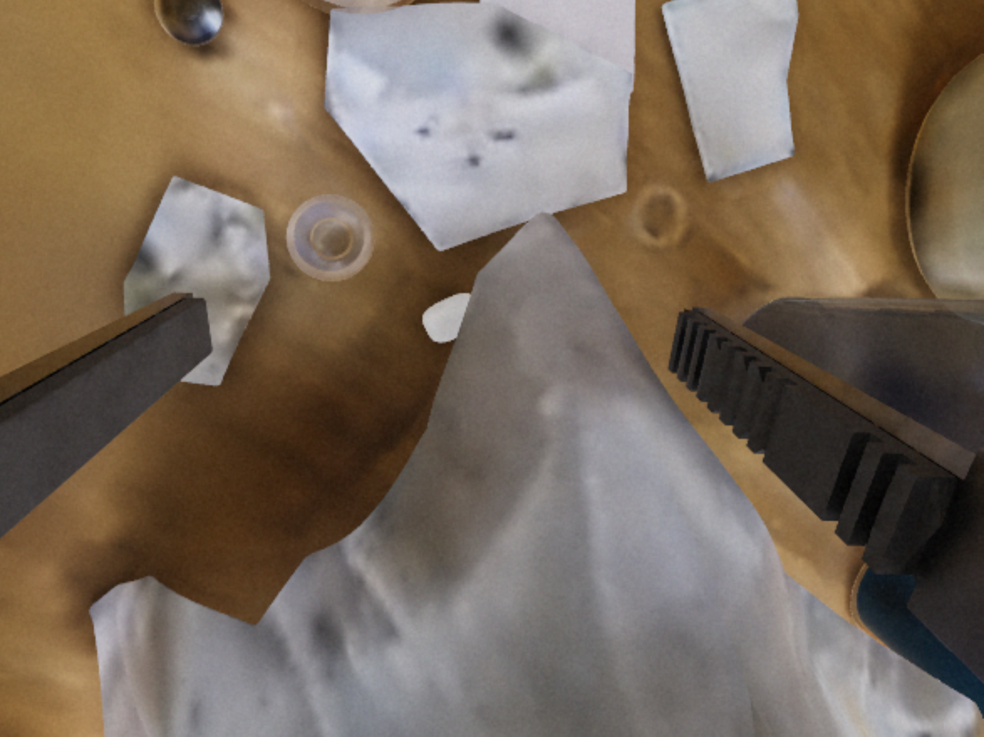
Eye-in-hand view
Determine whether the gripper is lined up with the white paper seen at 450,92 to a tolerance of 0.04 m. Write 1 for yes and 0 for no.
0
Would the white paper seen at 450,92 remain out ahead of the end effector after it moves 0.14 m forward? Write 1 for yes and 0 for no.
0
what in-plane offset gets the end effector aligned with the spot at 771,104 in the wrist cam view
0.119 m right, 0.049 m up.
Is the gripper lined up with the spot at 548,272 to within 0.04 m? Write 1 for yes and 0 for no.
1
how much do we shift the wrist sideways to center the fingers on the spot at 252,228
0.056 m left.
